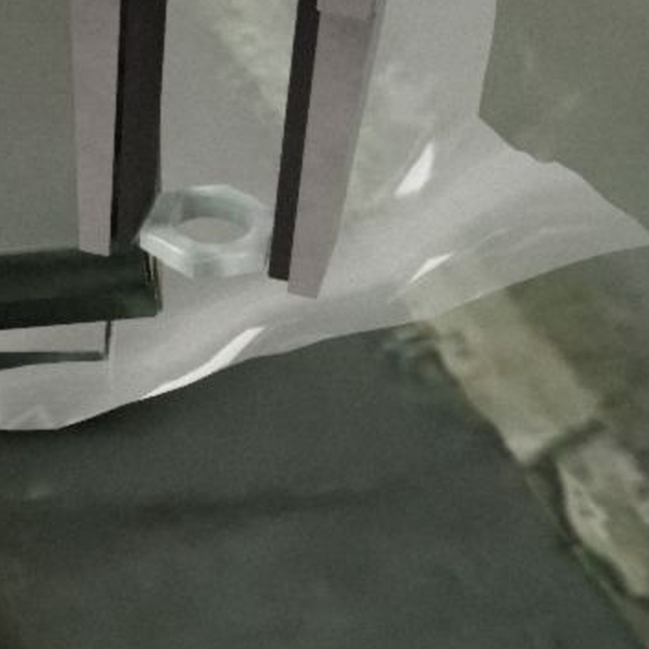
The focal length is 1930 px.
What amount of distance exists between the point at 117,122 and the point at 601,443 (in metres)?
0.202

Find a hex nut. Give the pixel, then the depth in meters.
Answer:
(188, 264), 0.255 meters

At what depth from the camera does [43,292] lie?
0.392 metres

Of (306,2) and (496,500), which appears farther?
(496,500)

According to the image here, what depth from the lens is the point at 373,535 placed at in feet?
1.315

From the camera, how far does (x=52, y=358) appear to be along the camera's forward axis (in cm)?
39.9

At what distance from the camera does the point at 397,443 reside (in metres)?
0.421

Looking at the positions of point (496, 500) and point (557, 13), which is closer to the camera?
point (496, 500)

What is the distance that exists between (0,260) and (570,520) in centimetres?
12.9

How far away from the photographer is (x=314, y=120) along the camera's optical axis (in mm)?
240

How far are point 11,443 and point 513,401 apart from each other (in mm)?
111

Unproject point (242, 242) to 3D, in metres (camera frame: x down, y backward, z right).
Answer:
(-0.011, -0.258, -0.011)

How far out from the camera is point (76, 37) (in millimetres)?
240

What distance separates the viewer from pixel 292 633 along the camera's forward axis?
0.381 m

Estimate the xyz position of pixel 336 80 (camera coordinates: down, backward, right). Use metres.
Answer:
(-0.030, -0.236, 0.001)

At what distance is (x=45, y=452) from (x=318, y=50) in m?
0.201

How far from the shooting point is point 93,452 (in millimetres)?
416

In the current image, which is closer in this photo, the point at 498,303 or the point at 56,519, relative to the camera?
the point at 56,519
